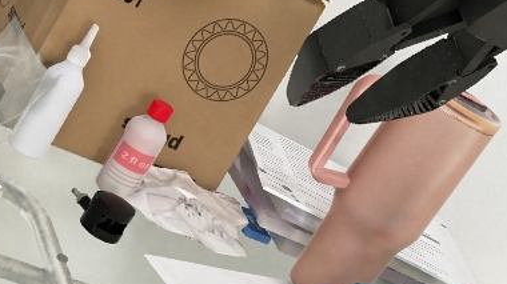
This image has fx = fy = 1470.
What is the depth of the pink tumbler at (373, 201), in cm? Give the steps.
Real size ≈ 13.8 cm
Edges: (308, 161), (423, 231)
Size in the image = sqrt((423 - 308)^2 + (231 - 161)^2) = 135 px
Distance = focal length * real size / size in the image = 1470 * 13.8 / 135 = 150.3 cm
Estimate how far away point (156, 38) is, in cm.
147.1
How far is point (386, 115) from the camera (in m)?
0.891
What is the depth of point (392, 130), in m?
1.464
